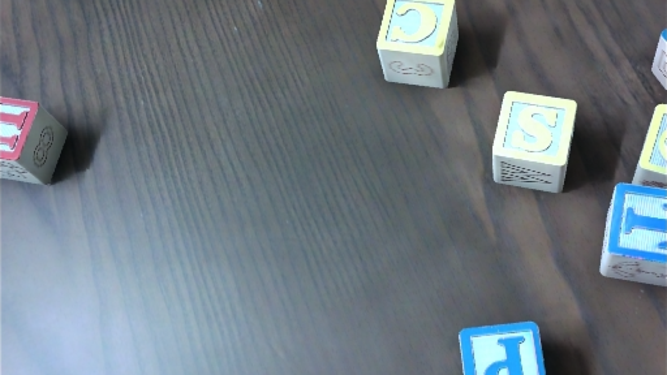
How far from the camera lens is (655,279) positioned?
1.174 ft

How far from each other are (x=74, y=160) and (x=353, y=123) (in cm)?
13.7

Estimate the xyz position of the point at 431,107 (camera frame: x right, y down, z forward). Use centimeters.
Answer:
(4.5, -3.7, 41.3)

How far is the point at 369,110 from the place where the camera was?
41.8 cm

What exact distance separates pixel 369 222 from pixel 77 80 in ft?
0.557

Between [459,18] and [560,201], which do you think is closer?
[560,201]

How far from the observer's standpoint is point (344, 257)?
1.291 ft

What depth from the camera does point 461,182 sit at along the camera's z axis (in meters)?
0.397

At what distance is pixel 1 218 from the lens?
1.417 ft

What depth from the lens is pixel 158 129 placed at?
1.427 feet

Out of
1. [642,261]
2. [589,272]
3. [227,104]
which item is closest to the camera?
[642,261]

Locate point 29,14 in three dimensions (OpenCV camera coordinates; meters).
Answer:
(-0.160, -0.091, 0.475)

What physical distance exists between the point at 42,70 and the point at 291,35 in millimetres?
130

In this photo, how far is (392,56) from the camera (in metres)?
0.398

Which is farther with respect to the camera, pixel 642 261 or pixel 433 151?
pixel 433 151

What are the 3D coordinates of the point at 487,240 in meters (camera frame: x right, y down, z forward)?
(0.066, 0.022, 0.385)

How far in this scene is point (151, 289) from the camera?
1.326ft

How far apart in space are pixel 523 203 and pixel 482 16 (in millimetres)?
96

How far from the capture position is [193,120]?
1.422 ft

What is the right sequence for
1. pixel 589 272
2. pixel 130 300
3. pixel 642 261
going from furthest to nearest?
pixel 130 300 > pixel 589 272 > pixel 642 261

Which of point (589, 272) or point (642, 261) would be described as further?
point (589, 272)

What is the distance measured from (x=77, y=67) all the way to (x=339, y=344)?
199 mm

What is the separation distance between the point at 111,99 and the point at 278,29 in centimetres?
8.9
